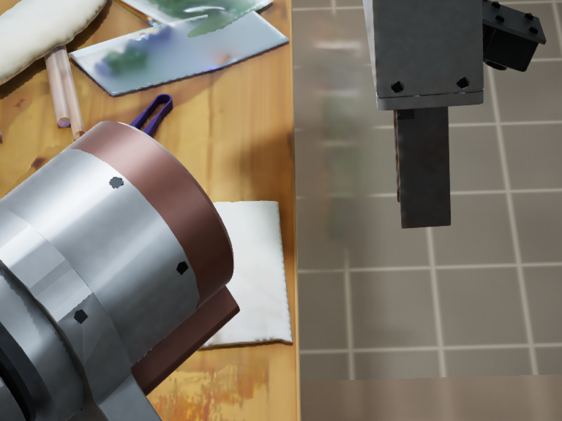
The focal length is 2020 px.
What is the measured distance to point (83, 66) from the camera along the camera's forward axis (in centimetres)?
147.2

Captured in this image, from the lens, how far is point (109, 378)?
1.990 feet

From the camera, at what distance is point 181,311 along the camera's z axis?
62.3 centimetres

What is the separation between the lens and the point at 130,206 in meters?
0.607

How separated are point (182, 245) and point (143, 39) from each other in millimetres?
895

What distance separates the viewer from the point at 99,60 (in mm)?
1476

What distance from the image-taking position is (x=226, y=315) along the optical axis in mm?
653

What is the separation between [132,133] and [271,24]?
89.5 cm

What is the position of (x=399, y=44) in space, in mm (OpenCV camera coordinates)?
(48, -67, 814)

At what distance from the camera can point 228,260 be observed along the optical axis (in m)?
0.628

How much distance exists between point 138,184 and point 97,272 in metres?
0.031

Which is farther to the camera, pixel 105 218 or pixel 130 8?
pixel 130 8

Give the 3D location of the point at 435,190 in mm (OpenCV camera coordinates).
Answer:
(70, -9, 911)

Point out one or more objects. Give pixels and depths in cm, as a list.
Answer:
- purple thread snips (157,99): 143.7 cm
- thin rod (64,68): 146.5 cm
- flat packet (117,58): 147.7 cm

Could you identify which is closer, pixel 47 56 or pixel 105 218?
pixel 105 218

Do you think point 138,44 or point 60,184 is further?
point 138,44

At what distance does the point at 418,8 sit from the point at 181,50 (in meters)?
0.689

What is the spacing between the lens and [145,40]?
1492 mm
